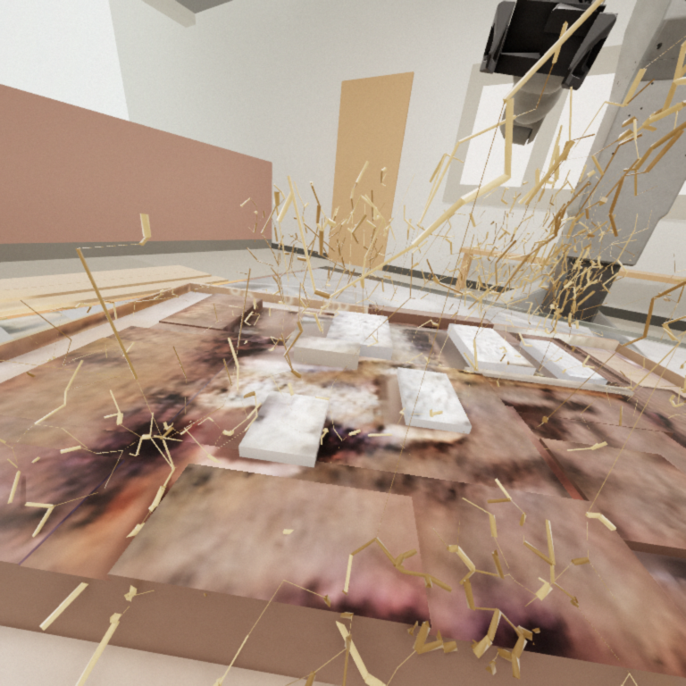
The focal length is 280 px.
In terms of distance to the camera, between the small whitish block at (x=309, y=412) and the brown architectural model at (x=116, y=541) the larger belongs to the small whitish block.
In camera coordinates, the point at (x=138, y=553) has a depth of 7.5 centimeters.
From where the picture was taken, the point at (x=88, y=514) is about 8.5 centimeters away.
